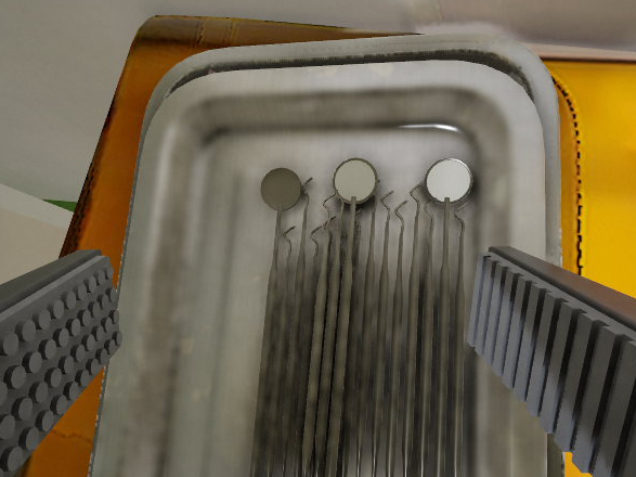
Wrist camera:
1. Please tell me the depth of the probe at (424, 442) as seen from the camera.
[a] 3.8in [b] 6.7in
b
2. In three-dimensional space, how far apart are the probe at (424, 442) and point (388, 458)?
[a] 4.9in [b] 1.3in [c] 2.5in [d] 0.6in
d
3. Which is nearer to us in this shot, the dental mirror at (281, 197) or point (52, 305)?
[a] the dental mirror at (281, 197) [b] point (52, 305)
b
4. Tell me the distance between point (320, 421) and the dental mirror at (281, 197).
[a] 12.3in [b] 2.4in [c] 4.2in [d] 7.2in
c
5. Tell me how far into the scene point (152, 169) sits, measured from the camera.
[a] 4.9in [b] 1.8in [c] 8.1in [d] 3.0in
c
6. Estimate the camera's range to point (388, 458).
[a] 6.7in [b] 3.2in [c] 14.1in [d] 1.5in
a
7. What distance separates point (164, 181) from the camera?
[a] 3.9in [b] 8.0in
b
